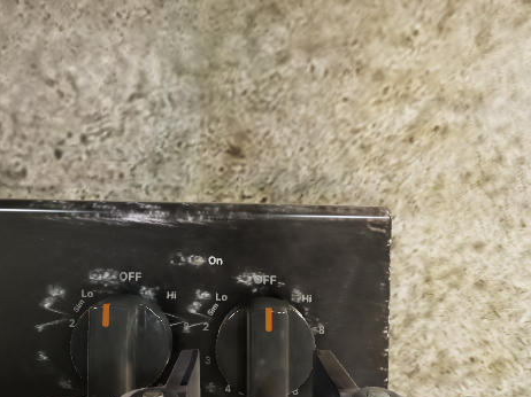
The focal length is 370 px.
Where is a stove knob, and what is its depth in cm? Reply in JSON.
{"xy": [128, 351], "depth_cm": 16.8}
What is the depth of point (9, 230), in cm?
20.0
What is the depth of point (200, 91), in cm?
26.2
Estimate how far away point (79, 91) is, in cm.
26.4
